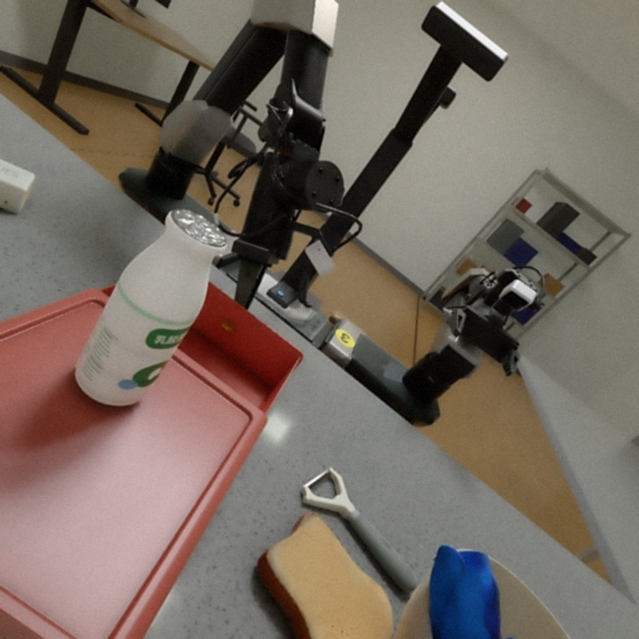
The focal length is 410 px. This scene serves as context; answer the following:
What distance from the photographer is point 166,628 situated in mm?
269

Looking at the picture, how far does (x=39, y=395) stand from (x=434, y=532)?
46.5 centimetres

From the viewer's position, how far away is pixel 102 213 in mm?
609

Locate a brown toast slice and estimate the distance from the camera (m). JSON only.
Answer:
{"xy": [323, 582], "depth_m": 0.339}

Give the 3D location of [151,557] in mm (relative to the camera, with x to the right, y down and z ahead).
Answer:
(-93, 131, 224)

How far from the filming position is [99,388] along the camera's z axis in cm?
26.4

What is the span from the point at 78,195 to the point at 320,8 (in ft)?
1.388

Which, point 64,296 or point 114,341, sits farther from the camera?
point 64,296

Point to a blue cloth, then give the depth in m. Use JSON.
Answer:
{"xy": [464, 574], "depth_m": 0.276}

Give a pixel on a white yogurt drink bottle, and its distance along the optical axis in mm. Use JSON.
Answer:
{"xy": [123, 372], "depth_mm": 258}

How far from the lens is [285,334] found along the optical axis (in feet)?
2.184

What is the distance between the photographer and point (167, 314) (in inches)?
9.43

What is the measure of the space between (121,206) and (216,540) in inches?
21.25

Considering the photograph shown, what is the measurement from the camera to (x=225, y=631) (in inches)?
11.35

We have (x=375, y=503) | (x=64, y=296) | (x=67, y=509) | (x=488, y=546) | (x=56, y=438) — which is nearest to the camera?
(x=67, y=509)

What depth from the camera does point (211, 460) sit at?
0.297 meters

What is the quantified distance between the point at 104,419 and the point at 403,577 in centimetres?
32.3

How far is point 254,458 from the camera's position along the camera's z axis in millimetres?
426

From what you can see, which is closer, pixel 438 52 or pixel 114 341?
pixel 114 341

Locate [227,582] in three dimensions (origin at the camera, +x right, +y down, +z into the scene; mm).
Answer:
(-71, 203, 315)
